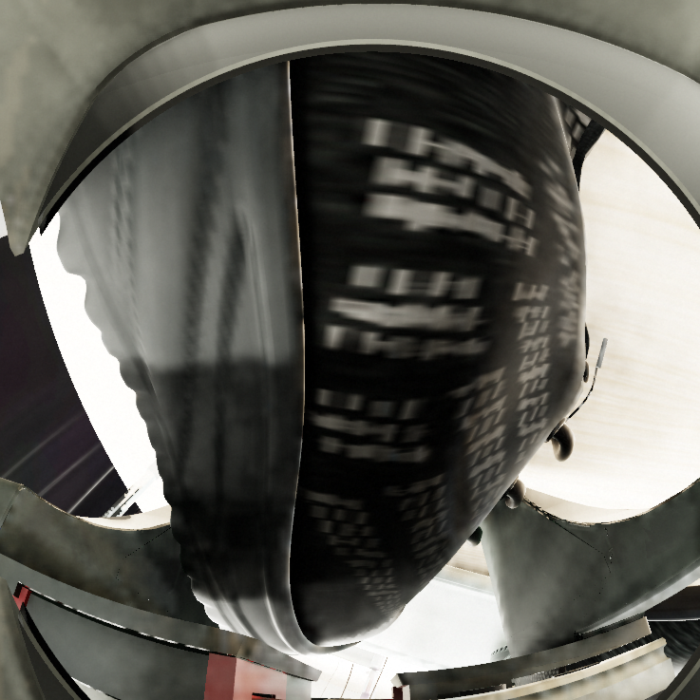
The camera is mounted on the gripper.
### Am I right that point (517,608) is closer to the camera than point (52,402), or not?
yes

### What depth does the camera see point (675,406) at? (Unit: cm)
I'd estimate 9.9 cm.

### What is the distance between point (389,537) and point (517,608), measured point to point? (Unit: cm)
They're about 6.5 cm apart.

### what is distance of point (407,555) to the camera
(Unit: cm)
Depth: 6.7 cm.

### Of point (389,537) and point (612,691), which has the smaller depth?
Point (612,691) is nearer the lens.

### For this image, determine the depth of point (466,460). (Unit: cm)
6.1 cm, roughly.

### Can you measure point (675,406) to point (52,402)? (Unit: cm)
Estimated: 146.7 cm.

